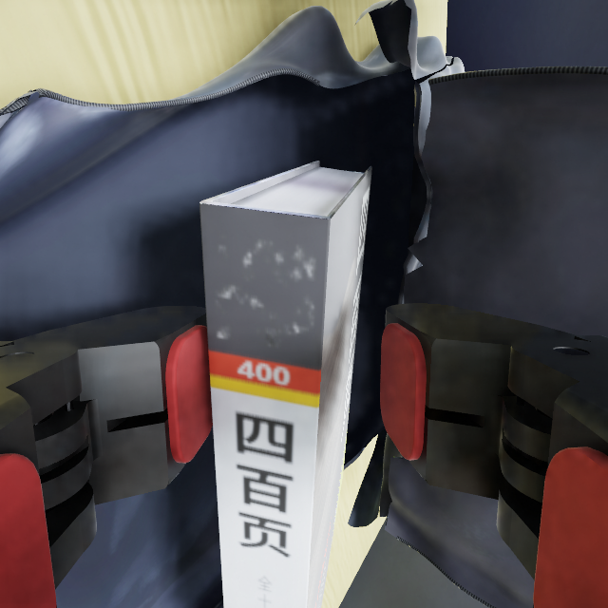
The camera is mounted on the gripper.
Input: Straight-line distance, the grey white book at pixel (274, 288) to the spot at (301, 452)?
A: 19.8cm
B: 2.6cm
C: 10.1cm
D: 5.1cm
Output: D: 5.1cm
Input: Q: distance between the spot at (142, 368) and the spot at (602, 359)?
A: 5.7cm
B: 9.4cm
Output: B: 9.4cm
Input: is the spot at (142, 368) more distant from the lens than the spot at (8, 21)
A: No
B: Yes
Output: A: No
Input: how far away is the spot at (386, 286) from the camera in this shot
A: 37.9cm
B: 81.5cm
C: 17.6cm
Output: A: 37.9cm
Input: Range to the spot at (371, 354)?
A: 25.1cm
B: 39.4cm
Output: B: 39.4cm
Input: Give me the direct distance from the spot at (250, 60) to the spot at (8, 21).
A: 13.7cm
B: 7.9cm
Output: B: 7.9cm
